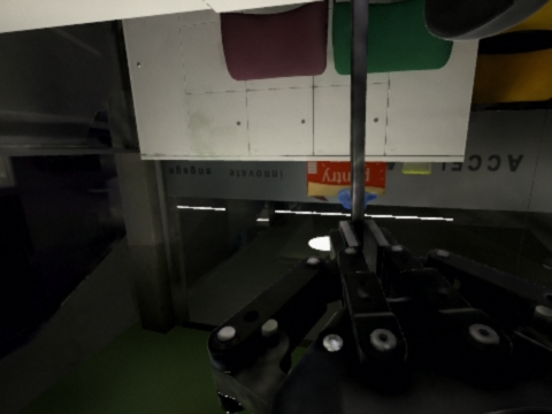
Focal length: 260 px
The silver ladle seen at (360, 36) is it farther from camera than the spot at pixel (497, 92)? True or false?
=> false
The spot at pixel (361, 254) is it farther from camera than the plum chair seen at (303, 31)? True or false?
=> false
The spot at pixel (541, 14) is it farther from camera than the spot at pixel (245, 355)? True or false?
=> true
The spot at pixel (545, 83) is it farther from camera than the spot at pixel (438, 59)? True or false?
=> true
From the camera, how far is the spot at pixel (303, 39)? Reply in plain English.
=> Depth: 1.128 m.
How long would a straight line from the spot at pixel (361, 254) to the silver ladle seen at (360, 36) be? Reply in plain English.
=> Close to 0.104 m.
